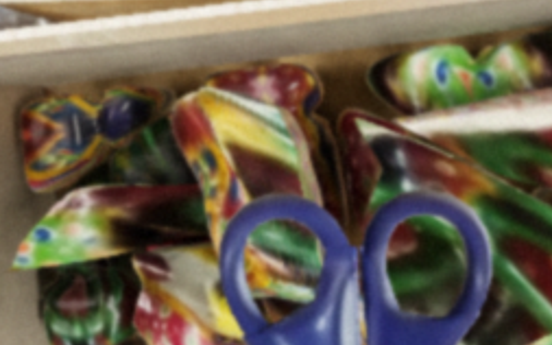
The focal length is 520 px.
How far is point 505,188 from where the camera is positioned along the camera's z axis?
0.627 feet

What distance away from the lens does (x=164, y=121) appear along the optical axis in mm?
256

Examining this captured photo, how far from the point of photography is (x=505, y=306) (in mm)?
199

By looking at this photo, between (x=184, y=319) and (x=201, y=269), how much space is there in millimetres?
23

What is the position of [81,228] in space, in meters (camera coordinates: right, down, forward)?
(-0.079, 0.023, 0.231)

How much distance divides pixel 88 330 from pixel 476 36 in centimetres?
25.4

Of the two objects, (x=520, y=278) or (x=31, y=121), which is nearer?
(x=520, y=278)

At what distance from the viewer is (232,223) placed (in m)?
0.135

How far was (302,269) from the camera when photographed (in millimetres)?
190

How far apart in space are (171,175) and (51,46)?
0.097 m

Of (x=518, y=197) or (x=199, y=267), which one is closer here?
(x=518, y=197)

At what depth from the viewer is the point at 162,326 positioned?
23.8 cm

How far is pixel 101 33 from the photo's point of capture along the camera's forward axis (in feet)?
0.551

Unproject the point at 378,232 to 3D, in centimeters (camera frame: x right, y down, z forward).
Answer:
(2.6, 1.5, 12.9)

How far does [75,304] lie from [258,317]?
0.168 meters

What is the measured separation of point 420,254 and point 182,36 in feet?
0.387

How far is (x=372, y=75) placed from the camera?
0.245 metres

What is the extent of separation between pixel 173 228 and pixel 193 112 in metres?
0.073

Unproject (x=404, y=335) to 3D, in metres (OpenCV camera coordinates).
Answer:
(0.032, 0.041, 0.127)

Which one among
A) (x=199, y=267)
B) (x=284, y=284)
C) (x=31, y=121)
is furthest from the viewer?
(x=31, y=121)

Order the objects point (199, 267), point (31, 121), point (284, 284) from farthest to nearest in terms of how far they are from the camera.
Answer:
point (31, 121)
point (199, 267)
point (284, 284)

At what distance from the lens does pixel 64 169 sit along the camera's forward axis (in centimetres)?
26.8
